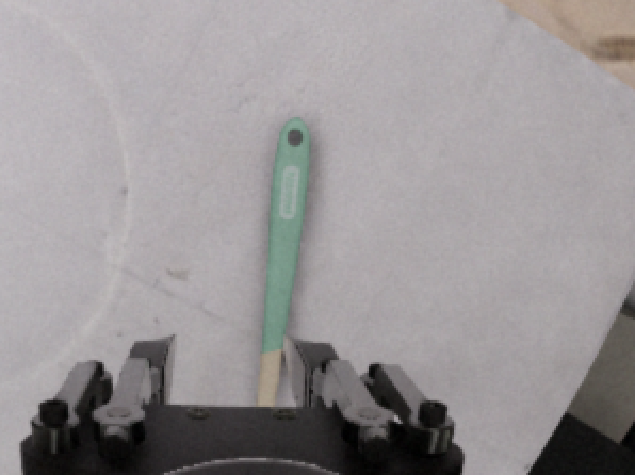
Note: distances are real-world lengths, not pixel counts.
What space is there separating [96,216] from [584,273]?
24.1 centimetres

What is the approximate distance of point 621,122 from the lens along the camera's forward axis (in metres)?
0.291

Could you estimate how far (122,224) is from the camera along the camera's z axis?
27.8 centimetres

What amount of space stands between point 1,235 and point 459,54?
237 millimetres

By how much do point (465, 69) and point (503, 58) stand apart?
0.021 m

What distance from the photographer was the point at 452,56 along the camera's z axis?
0.282 metres

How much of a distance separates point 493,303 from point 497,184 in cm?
5.7

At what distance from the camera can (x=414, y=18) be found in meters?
0.279

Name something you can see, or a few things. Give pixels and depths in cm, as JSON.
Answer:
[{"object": "green handled basting brush", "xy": [280, 286], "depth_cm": 27.8}]

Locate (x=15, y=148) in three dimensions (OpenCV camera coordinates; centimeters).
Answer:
(-14.4, -4.4, 27.1)

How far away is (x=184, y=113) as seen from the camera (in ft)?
0.905

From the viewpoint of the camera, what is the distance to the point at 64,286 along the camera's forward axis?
0.914ft

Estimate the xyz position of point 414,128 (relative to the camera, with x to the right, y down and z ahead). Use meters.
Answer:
(0.045, -0.050, 0.284)

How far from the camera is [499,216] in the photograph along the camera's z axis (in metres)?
0.290

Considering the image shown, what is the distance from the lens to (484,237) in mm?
290
